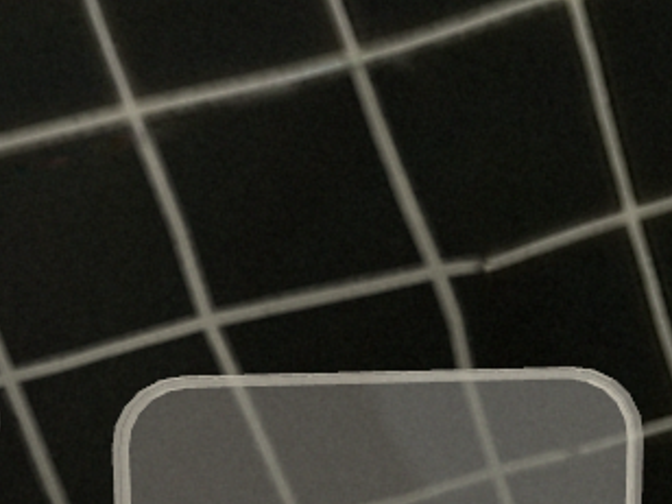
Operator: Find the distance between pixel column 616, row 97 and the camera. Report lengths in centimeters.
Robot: 13.3 centimeters
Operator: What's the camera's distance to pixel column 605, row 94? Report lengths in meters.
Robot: 0.133 meters
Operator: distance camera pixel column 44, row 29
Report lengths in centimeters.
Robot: 13.6 centimeters
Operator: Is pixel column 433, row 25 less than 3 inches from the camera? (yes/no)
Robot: no
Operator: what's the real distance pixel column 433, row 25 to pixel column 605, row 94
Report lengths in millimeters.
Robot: 28 millimeters
